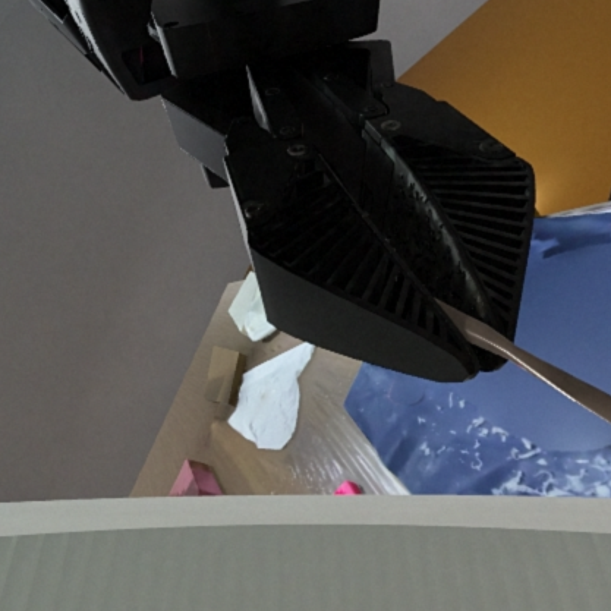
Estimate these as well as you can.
From the fingertips, the distance to the flat white tissue at (273, 415) comes to 0.449 m.
